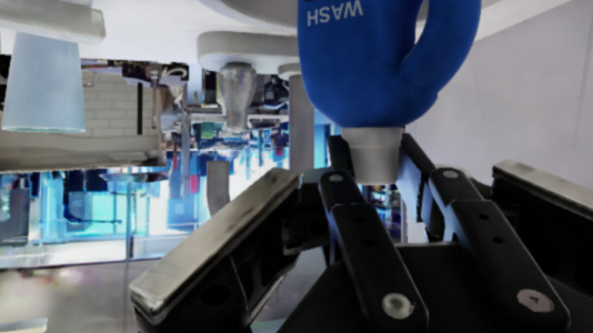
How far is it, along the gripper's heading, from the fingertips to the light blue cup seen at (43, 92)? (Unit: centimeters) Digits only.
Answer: 8.6
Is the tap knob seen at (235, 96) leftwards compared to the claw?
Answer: Yes.
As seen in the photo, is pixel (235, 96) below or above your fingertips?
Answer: Above.
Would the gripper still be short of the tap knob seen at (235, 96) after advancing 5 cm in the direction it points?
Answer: Yes.
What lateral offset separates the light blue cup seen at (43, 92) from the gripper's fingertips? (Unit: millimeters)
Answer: left: 192
